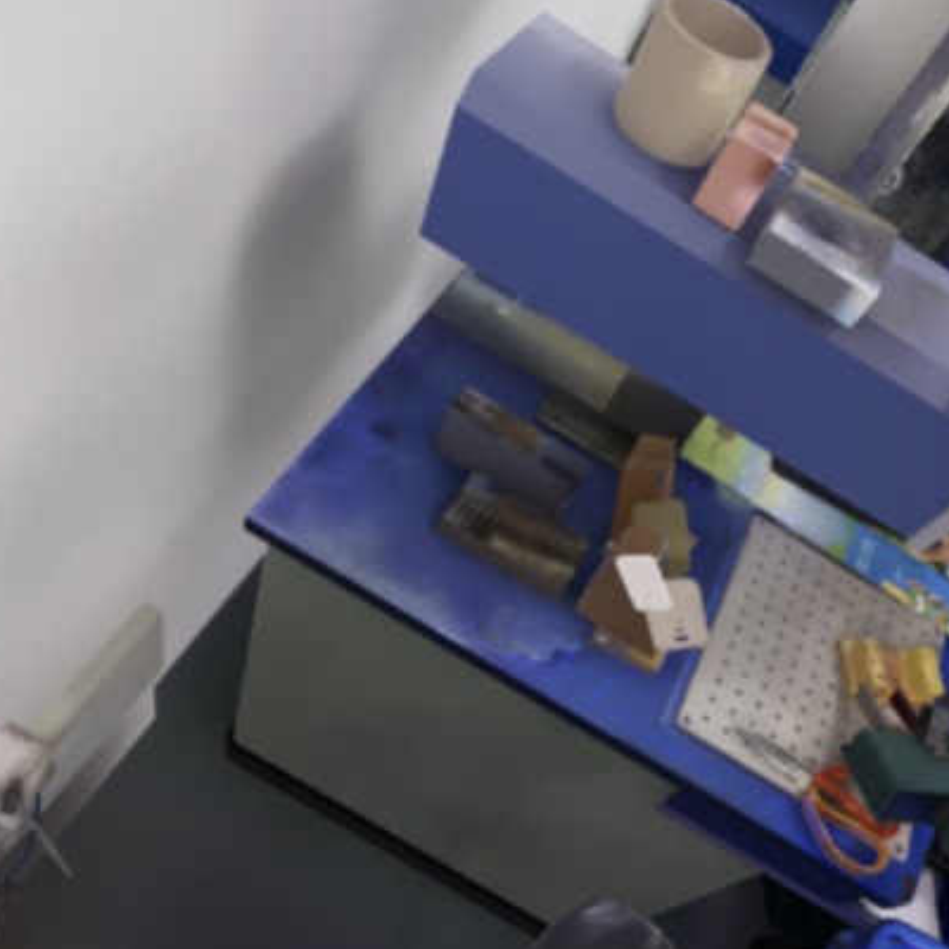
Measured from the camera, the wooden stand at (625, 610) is 84.0 cm away.
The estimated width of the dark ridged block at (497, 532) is 7.6 cm.
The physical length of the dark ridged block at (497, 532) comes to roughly 14.0 cm.
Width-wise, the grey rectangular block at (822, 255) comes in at 9.1 cm.
